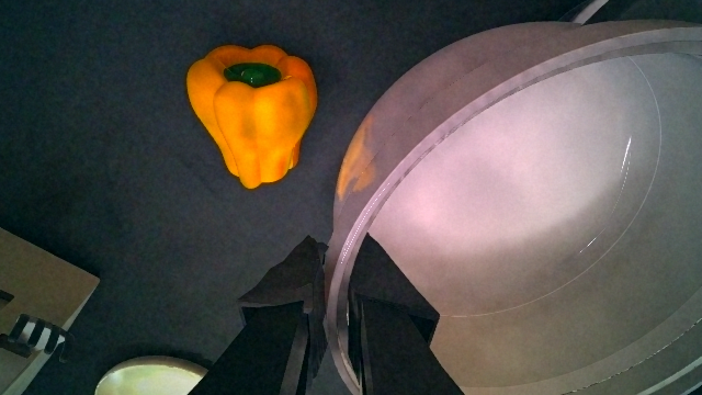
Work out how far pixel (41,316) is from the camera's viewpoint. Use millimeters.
215 millimetres
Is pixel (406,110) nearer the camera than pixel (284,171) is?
Yes
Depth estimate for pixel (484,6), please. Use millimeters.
179 millimetres
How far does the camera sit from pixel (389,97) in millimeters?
101 millimetres
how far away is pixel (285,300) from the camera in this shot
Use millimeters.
77 millimetres
